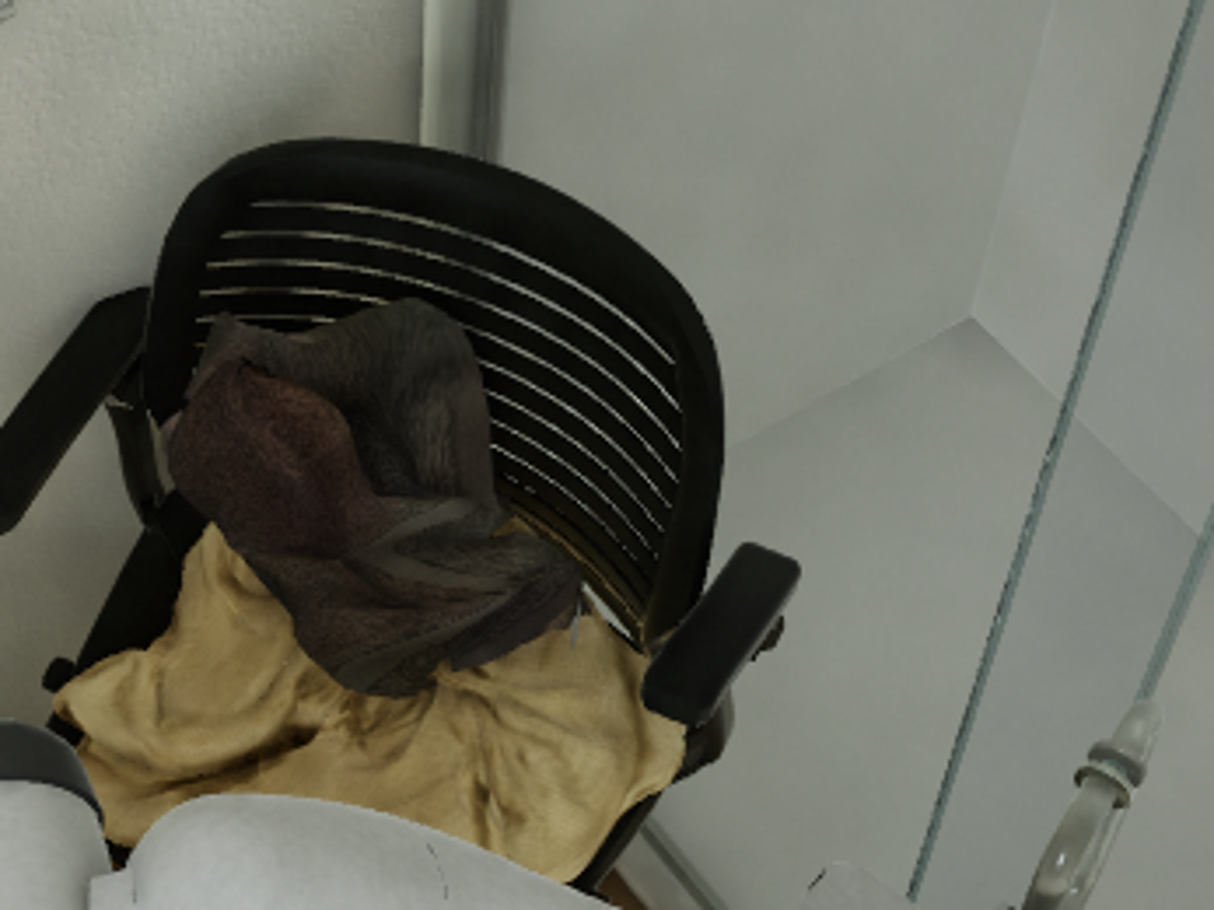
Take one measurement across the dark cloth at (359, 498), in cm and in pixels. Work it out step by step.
Actual size: about 20.6 cm
Edges: (241, 556), (489, 436)
Size in the image = sqrt((489 - 241)^2 + (556 - 436)^2) = 276 px
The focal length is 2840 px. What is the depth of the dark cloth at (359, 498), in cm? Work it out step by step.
Depth = focal length * actual size / size in the image = 2840 * 20.6 / 276 = 212.0 cm
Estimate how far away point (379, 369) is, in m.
2.09
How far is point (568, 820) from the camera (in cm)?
210.8
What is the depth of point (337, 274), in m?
2.13
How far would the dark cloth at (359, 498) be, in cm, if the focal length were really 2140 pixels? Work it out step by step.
Depth = focal length * actual size / size in the image = 2140 * 20.6 / 276 = 159.7 cm
